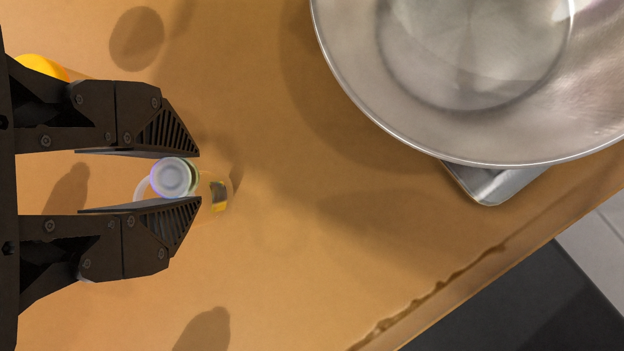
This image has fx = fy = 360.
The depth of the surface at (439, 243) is 26.0cm.
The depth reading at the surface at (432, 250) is 26.1cm.
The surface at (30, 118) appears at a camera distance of 10.1cm.
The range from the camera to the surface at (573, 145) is 17.3cm.
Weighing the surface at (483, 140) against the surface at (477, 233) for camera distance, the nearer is the surface at (483, 140).
